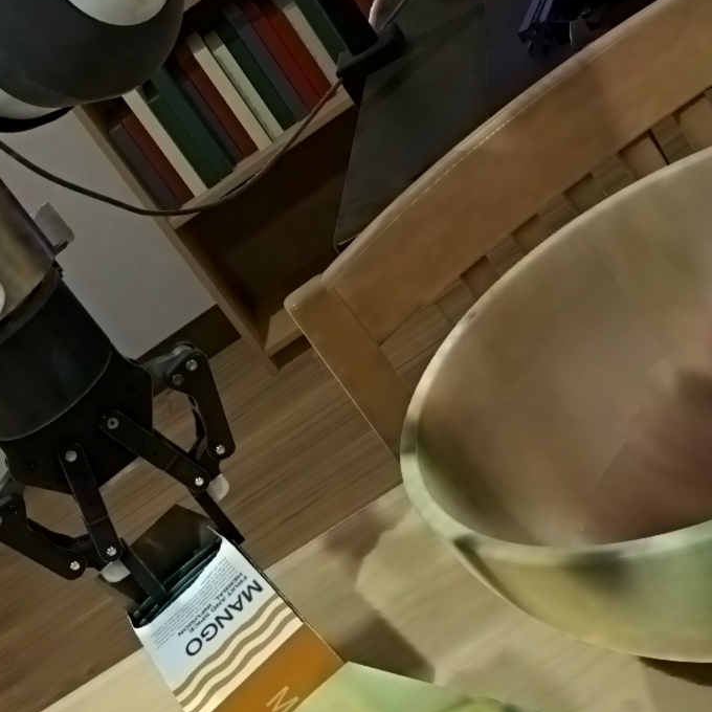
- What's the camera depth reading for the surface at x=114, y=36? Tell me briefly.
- About 0.576 m from the camera.
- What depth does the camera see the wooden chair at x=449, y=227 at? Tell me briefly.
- It's about 0.929 m away.
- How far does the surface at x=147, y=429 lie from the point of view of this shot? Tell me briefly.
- That's 0.697 m.
